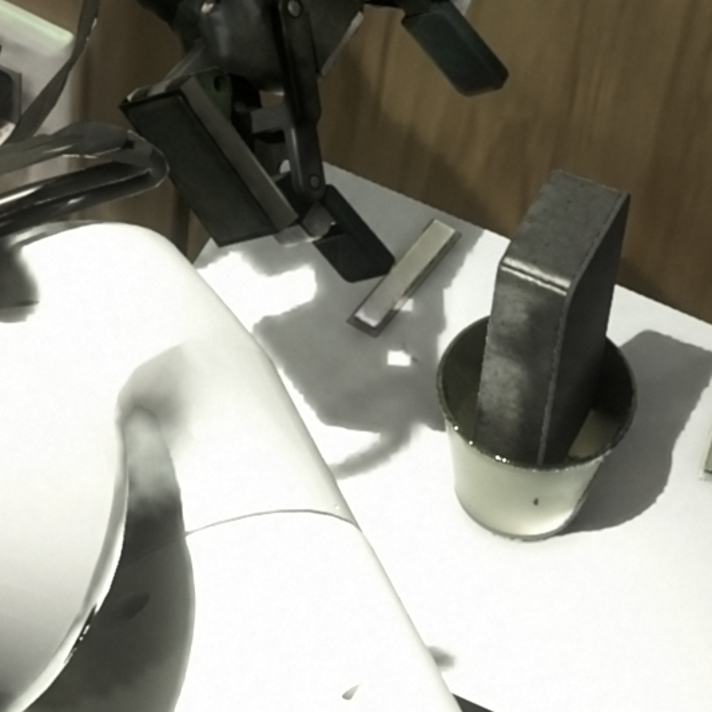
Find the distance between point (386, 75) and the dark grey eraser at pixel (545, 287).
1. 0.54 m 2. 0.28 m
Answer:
1. 0.54 m
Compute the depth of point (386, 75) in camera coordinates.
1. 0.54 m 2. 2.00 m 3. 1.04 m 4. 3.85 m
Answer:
2. 2.00 m
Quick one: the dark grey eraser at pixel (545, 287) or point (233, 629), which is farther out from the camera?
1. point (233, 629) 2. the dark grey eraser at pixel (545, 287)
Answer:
2. the dark grey eraser at pixel (545, 287)
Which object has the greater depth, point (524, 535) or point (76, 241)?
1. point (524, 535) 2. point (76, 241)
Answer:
1. point (524, 535)
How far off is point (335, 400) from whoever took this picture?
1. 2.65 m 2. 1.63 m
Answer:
2. 1.63 m
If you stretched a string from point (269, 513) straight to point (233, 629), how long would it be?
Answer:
0.04 m
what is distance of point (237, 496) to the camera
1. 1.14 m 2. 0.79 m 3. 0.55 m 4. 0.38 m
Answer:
1. 1.14 m
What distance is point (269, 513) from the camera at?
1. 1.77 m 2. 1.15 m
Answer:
2. 1.15 m
